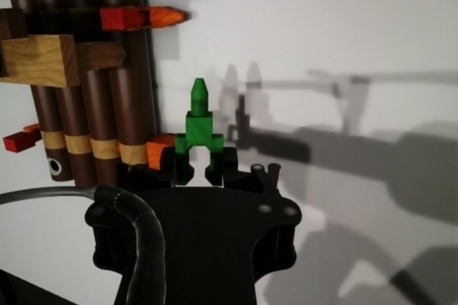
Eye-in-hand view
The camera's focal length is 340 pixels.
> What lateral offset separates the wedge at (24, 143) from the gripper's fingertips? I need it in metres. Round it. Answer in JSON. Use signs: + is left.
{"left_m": 0.16}
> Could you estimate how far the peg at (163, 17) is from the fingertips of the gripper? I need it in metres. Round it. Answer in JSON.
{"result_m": 0.10}
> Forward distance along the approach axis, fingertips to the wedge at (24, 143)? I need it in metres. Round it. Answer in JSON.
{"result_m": 0.08}
